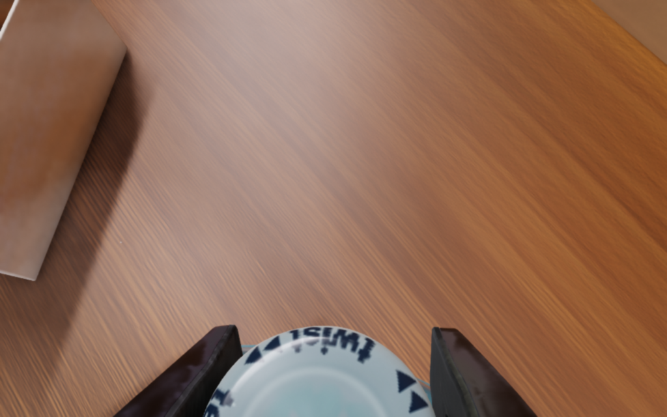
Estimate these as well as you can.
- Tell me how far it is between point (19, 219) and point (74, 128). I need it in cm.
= 7.2
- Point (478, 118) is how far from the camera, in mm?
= 355
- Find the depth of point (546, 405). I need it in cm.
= 29.6
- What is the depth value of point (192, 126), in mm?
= 374
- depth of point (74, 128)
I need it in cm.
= 35.7
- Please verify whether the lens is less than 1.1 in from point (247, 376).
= nope
